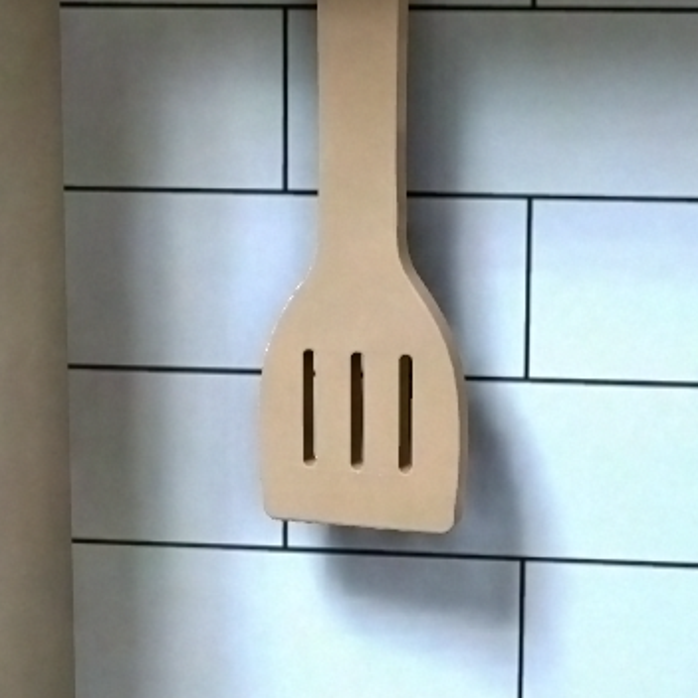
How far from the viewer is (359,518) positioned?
0.387 m

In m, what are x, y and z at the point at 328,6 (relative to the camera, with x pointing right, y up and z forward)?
(-0.004, 0.063, 0.373)

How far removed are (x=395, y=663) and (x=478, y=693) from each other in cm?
1.8

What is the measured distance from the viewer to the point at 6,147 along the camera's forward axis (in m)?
0.373

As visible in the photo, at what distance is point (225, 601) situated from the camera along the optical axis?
422mm

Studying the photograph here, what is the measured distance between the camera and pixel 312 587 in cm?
41.9

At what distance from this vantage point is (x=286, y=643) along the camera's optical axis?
42.2cm

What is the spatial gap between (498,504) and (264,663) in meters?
0.060

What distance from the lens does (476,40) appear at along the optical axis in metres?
0.395

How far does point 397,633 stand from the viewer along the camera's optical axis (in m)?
0.418

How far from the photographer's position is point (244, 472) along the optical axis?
1.367ft

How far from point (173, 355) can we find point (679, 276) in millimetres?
104

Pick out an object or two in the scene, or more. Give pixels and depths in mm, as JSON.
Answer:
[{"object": "wooden spatula", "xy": [359, 207], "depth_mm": 377}]

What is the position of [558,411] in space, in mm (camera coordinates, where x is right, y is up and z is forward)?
(42, -13, 406)

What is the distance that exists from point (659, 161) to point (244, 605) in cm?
12.5
